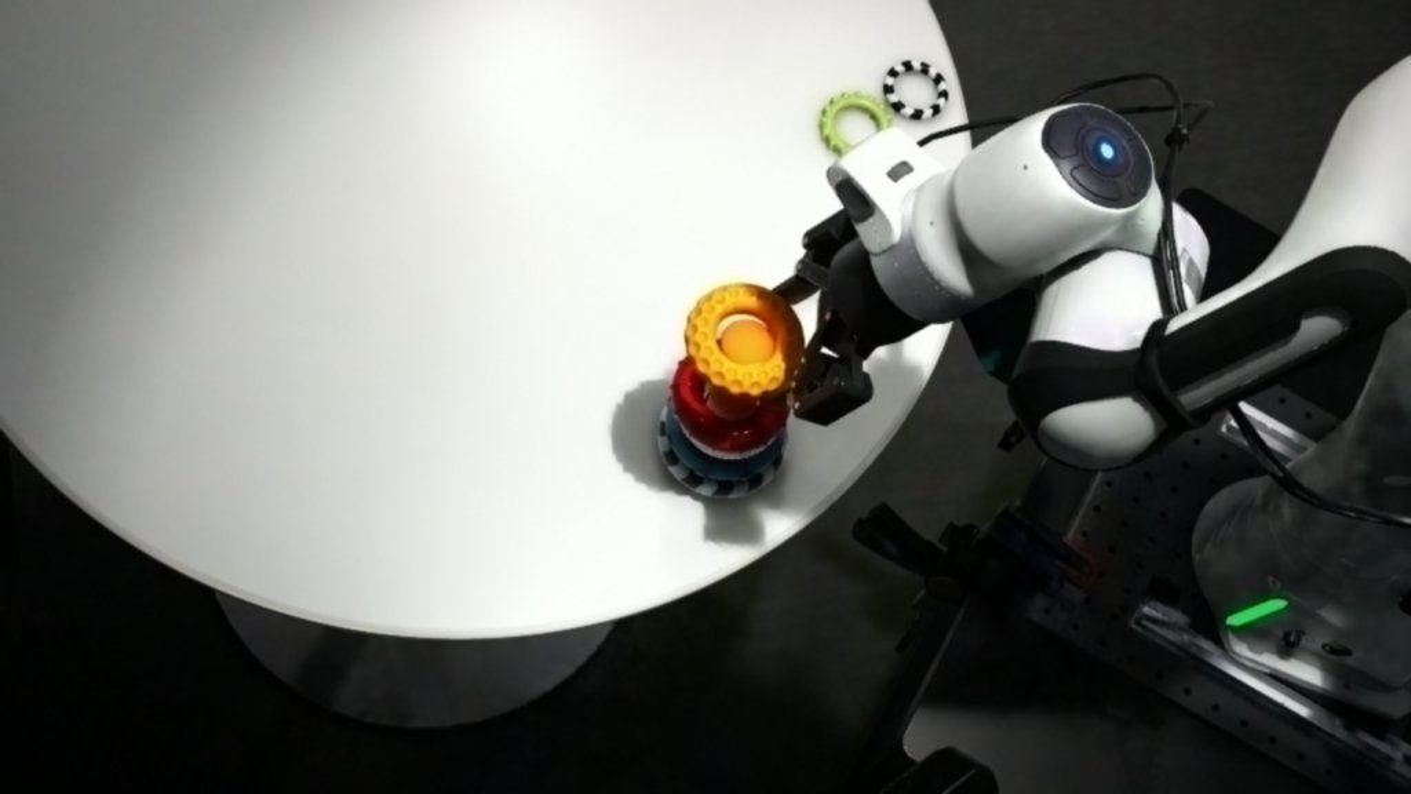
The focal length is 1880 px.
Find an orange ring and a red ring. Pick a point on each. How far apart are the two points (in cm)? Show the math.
Orange ring: pixel (757, 301), depth: about 135.5 cm
Red ring: pixel (758, 436), depth: about 142.2 cm
Gap in the image plane: about 9.9 cm
Depth gap = 142.2 - 135.5 = 6.7 cm
Total distance = sqrt(gap in the image plane^2 + depth gap^2) = sqrt(9.9^2 + 6.7^2) = 12.0 cm
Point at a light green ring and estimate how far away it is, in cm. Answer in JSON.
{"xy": [849, 99], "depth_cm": 166.8}
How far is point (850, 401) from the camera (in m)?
1.263
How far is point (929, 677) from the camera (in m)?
1.489
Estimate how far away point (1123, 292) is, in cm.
111.3
